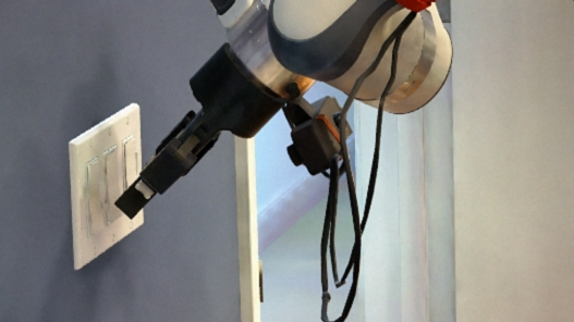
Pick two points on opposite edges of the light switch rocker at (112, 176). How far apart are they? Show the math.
True size ~ 6.0 cm
Edge pixels: (111, 152), (116, 219)
Apparent size = sqrt((116 - 111)**2 + (219 - 152)**2) = 67 px
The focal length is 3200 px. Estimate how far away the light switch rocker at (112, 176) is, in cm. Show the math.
Distance from the camera = focal length * true size / apparent size = 3200 * 6.0 / 67 = 286.6 cm
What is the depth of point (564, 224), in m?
3.967
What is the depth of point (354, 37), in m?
2.580
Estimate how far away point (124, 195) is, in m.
2.820
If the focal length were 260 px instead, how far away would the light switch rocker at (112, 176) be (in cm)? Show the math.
Distance from the camera = focal length * true size / apparent size = 260 * 6.0 / 67 = 23.3 cm
